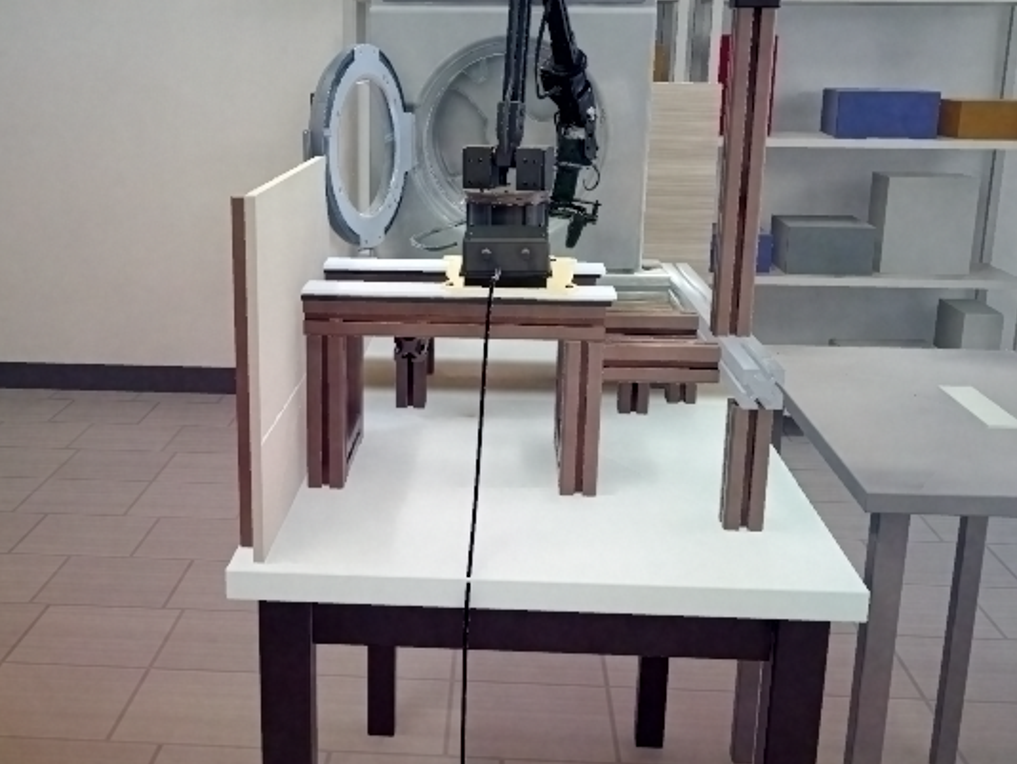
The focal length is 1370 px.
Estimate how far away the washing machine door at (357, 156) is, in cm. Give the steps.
Physical span ≈ 24.5 cm
Endpoints: (357, 44), (357, 247)
Span in pixels = 247 - 44 = 203 px
Distance from the camera = focal length · physical span / span in pixels = 1370 · 24.5 / 203 = 165.3 cm
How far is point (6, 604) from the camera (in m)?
3.063
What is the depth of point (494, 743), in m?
2.465
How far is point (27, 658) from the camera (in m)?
2.796
